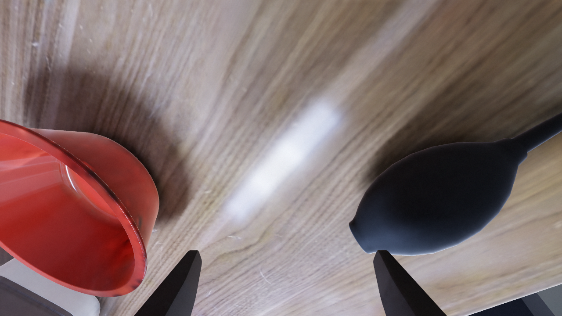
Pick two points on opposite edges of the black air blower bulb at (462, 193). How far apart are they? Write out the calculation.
True size ≈ 4.6 cm
Edge pixels: (446, 144), (476, 233)
Size in the image = √((476 - 446)² + (233 - 144)²) = 94 px
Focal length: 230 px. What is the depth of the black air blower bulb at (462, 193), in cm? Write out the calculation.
Depth = focal length × true size / size in the image = 230 × 4.6 / 94 = 11.3 cm
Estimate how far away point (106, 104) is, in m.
0.186
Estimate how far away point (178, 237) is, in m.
0.242
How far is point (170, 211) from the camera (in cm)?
22.7
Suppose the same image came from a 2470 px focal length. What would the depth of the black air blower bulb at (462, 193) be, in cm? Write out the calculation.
Depth = focal length × true size / size in the image = 2470 × 4.6 / 94 = 120.9 cm
